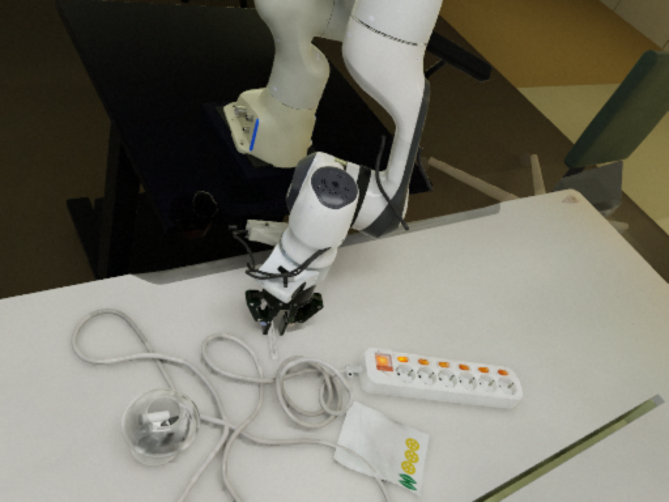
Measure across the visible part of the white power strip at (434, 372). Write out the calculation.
True size: about 7.7 cm
Endpoints: (431, 399), (436, 358)
Size in the image = sqrt((436 - 431)^2 + (399 - 358)^2) = 41 px
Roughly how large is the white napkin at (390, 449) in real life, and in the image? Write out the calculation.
True size: about 15.0 cm
Endpoints: (341, 430), (424, 463)
Size in the image = sqrt((424 - 341)^2 + (463 - 430)^2) = 89 px
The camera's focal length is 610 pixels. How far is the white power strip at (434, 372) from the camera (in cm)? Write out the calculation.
Depth = focal length * true size / size in the image = 610 * 7.7 / 41 = 114.6 cm
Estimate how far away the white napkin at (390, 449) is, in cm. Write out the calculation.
Depth = focal length * true size / size in the image = 610 * 15.0 / 89 = 102.8 cm
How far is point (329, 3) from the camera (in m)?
1.063
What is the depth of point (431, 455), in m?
1.022
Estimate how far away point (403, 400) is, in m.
1.078
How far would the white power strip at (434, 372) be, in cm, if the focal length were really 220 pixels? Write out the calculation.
Depth = focal length * true size / size in the image = 220 * 7.7 / 41 = 41.3 cm
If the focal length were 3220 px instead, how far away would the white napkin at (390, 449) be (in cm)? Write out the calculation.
Depth = focal length * true size / size in the image = 3220 * 15.0 / 89 = 542.7 cm
